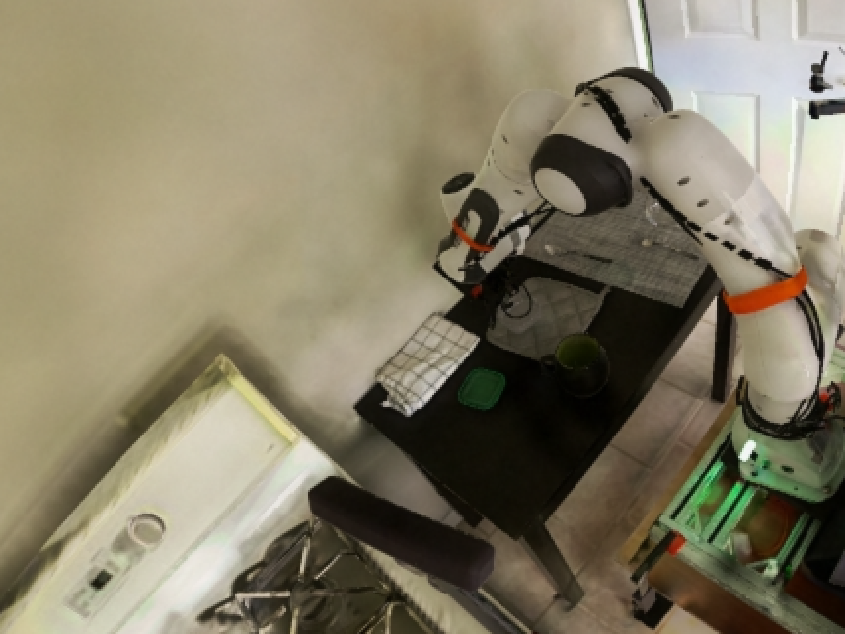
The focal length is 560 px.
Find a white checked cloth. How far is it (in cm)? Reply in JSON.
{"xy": [429, 362], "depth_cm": 124.0}
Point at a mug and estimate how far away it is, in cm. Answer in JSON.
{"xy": [593, 370], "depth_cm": 100.7}
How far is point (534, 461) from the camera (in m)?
1.03
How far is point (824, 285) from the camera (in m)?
0.58
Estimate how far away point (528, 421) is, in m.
1.09
